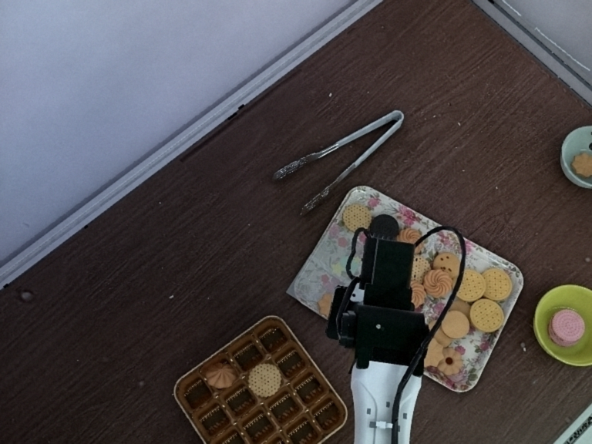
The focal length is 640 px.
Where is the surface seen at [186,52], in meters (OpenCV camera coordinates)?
(-0.159, -0.246, 0.933)

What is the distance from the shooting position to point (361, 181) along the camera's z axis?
104.5 centimetres

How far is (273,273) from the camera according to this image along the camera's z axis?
99.5 centimetres

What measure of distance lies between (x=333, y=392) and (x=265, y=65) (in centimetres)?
57.6

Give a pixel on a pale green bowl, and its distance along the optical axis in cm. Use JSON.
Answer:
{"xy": [569, 147], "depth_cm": 105.1}

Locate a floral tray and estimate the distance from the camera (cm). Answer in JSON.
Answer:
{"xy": [484, 344], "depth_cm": 95.7}

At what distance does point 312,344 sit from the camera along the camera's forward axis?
3.154 feet

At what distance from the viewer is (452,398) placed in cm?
93.9

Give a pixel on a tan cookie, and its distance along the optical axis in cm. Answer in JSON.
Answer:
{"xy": [356, 211], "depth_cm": 101.5}

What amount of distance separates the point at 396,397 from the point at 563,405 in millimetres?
475

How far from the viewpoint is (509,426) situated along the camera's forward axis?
928 millimetres

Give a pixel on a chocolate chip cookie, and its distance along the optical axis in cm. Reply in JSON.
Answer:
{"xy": [447, 264], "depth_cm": 98.6}

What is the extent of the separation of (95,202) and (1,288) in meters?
0.193

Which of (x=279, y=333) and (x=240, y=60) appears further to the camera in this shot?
(x=240, y=60)

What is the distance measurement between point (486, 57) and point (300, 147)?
368 millimetres

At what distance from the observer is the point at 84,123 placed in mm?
893

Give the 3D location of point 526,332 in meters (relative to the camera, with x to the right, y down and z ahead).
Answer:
(0.347, 0.167, 0.971)

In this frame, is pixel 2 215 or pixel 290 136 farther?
pixel 290 136

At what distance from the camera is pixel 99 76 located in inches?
32.97

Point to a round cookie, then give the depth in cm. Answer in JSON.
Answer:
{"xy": [265, 387], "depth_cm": 90.9}

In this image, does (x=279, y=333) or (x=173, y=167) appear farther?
(x=173, y=167)

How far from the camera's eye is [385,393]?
595 mm
